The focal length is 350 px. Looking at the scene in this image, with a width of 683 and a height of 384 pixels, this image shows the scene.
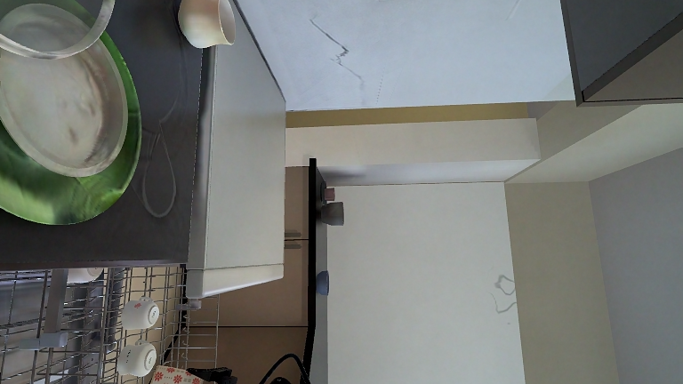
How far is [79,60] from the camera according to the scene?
310mm

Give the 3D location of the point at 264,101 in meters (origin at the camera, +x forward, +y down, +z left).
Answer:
(0.971, -0.249, 0.212)

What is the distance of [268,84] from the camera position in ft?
3.324

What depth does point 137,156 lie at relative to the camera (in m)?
0.372

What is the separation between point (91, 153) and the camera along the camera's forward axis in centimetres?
31.9

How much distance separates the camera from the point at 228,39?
21.27 inches

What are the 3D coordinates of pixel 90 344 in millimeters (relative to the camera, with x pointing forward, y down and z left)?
(852, 369, 608)

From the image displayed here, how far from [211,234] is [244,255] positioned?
0.581 feet

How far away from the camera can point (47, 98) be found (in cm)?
27.8

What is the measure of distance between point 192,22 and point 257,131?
417 mm

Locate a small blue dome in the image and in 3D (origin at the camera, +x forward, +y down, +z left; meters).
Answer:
(322, 284), at (1.962, 0.518, 0.107)

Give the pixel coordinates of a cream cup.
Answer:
(200, 29)

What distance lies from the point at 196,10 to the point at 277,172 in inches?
25.40

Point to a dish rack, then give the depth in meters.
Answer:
[12,301], 0.877 meters

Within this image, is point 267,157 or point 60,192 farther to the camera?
point 267,157

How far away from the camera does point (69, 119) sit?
0.299 m

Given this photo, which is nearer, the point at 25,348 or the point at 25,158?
the point at 25,158

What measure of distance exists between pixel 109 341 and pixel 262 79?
0.766 m

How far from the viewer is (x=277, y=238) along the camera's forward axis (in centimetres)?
108.0

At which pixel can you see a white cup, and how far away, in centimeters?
(147, 356), 86.1 centimeters

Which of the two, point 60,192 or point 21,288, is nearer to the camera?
point 60,192
